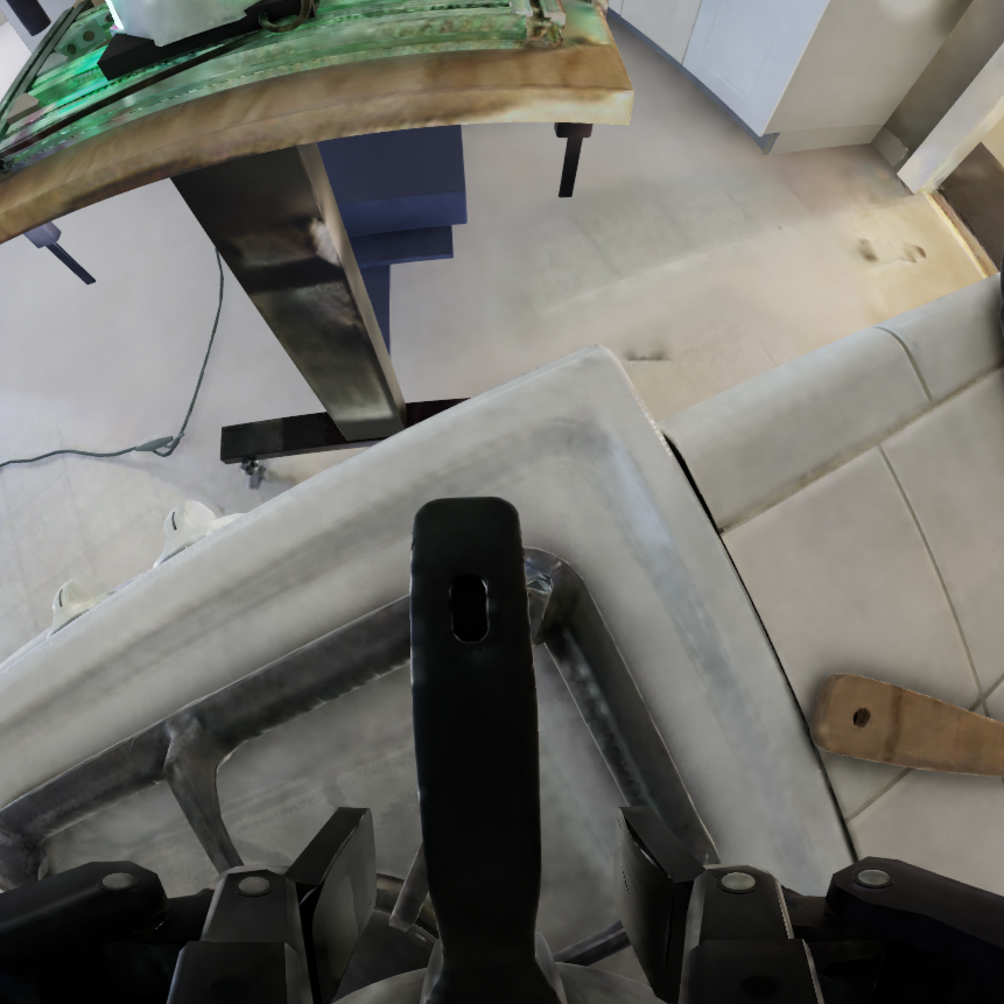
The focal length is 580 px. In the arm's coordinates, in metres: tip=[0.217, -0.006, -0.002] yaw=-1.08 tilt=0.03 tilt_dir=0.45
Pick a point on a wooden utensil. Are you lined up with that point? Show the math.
Wooden utensil: pixel (905, 735)
Spot straight below the gripper: (494, 762)
Error right in the picture ≈ 0.142 m
Error up in the picture ≈ 0.008 m
Picture right, in the arm's axes = (cos(yaw), sin(yaw)) = (cos(-1.08), sin(-1.08)) = (0.471, -0.882)
Picture up, in the arm's axes = (-sin(yaw), cos(yaw)) = (0.882, 0.471)
Move = error right × picture right + error up × picture up = 0.142 × (0.471, -0.882) + 0.008 × (0.882, 0.471) = (0.074, -0.121) m
New position = tip + move = (0.217, -0.006) + (0.074, -0.121) = (0.291, -0.127) m
Length of the move = √(0.074² + (-0.121)²) = 0.142 m
Lined up (within 0.02 m)? 0.142 ≥ 0.02, so no
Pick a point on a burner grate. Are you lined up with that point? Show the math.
Burner grate: pixel (93, 784)
Spot straight below the gripper: (494, 762)
Error right in the picture ≈ -0.138 m
Error up in the picture ≈ -0.009 m
Picture right, in the arm's axes = (cos(yaw), sin(yaw)) = (cos(-1.08), sin(-1.08)) = (0.471, -0.882)
Picture up, in the arm's axes = (-sin(yaw), cos(yaw)) = (0.882, 0.471)
Move = error right × picture right + error up × picture up = -0.138 × (0.471, -0.882) + (-0.009) × (0.882, 0.471) = (-0.073, 0.117) m
New position = tip + move = (0.217, -0.006) + (-0.073, 0.117) = (0.144, 0.111) m
Length of the move = √((-0.073)² + 0.117²) = 0.138 m
Lined up (within 0.02 m)? 0.138 ≥ 0.02, so no
